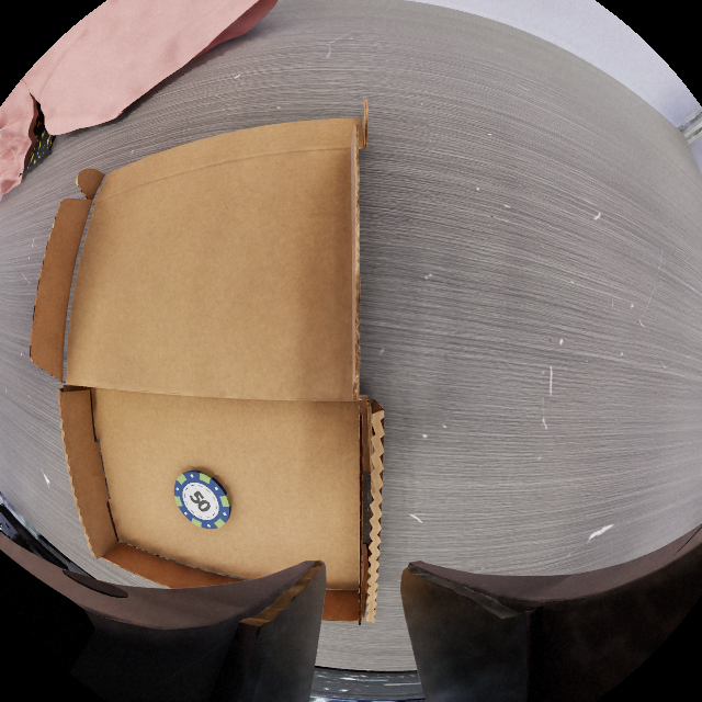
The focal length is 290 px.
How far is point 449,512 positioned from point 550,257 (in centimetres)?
16.9

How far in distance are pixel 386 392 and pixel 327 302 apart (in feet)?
0.19

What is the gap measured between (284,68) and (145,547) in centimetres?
40.2

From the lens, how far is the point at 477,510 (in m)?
0.15

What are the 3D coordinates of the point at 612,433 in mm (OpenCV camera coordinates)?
(187, 59, 146)

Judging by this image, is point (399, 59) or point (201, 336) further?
point (399, 59)

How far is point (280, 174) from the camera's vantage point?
131mm

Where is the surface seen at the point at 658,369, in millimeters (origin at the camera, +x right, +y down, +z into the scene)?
(251, 15, 145)

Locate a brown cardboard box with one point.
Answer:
[271,240]

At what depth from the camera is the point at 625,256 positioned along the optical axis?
5.88 inches

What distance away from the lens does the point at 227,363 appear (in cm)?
12.4

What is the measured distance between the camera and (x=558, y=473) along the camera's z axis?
0.15m

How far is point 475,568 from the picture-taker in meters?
0.15

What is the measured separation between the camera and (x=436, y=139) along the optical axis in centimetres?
15.6

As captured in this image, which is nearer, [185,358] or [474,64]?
[185,358]

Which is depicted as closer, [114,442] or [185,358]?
[185,358]

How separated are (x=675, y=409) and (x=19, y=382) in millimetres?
630

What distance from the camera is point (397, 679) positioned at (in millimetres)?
140
